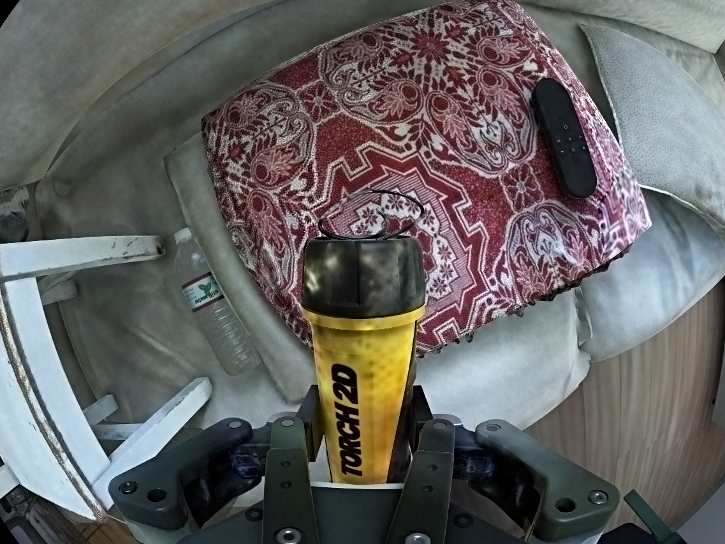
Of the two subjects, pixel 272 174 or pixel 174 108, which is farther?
pixel 174 108

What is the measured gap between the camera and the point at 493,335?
0.378m

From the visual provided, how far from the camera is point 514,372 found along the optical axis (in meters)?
0.355

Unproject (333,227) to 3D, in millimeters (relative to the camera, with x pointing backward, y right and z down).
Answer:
(-271, -26, -39)

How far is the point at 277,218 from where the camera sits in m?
0.275

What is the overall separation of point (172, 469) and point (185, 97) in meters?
0.533

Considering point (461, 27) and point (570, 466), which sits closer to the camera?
point (570, 466)

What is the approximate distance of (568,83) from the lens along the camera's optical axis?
0.215 meters

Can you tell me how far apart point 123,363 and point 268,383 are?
0.993 feet

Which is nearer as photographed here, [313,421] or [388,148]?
[313,421]

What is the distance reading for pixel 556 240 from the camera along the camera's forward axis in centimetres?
24.9

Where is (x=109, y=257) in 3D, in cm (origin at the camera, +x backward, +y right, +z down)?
(-28.4, -30.3, -1.7)

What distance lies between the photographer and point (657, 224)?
352 mm

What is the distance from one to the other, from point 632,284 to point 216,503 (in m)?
0.574

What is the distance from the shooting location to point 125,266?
0.413m

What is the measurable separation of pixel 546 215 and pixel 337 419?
0.249 metres

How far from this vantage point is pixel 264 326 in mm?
331
